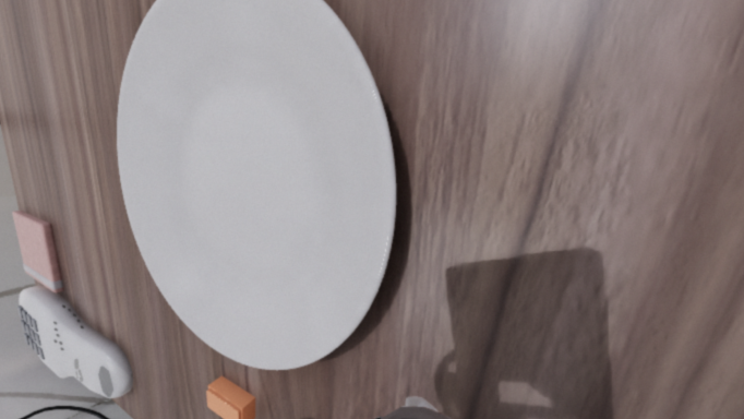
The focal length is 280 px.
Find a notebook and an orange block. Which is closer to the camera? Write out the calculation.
Notebook: at (36, 248), depth ≈ 29.8 cm
Orange block: at (231, 397), depth ≈ 17.5 cm
Comparison: 17.5 < 29.8
Closer to the camera: orange block
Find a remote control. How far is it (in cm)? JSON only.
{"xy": [58, 344], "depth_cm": 28.0}
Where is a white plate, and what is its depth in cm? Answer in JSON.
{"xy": [256, 239], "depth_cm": 14.1}
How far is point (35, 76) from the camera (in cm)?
24.3
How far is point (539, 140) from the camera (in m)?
0.09
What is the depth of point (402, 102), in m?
0.10
